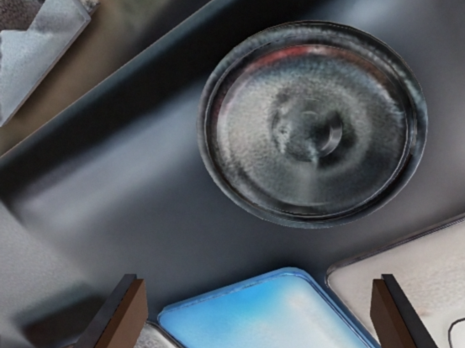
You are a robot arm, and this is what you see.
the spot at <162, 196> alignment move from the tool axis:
left 3.8cm / up 2.4cm
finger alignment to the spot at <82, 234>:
left 7.6cm / up 0.3cm
